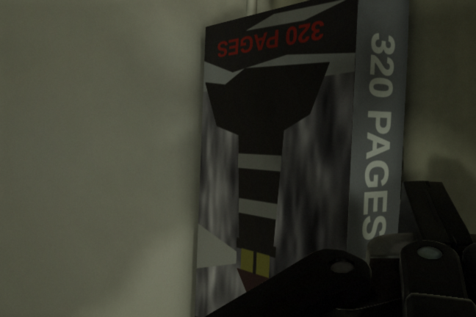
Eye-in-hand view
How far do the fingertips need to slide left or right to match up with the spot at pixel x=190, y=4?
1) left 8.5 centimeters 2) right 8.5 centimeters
1

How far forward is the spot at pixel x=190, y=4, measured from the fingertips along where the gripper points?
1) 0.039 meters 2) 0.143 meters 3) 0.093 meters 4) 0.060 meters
2

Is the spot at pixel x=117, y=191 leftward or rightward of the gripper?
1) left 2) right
1

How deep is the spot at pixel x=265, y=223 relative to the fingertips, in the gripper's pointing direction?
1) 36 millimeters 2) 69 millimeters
2

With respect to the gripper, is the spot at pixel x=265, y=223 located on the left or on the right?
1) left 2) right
1

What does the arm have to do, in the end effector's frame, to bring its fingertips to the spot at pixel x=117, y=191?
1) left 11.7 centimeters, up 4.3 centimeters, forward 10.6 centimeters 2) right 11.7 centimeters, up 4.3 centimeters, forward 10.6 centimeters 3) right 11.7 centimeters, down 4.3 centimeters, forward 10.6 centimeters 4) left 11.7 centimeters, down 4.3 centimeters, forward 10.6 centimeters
4

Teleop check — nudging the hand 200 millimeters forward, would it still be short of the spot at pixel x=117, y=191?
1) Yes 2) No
2

